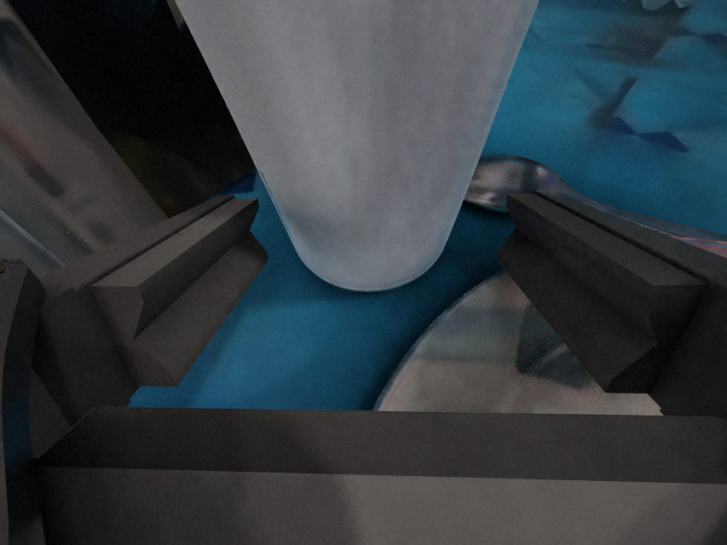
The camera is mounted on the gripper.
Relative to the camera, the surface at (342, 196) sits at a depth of 8.1 cm.
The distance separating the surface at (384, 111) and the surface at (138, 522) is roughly 6.5 cm.
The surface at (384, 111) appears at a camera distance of 6.1 cm.
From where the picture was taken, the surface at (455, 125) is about 7.0 cm away.
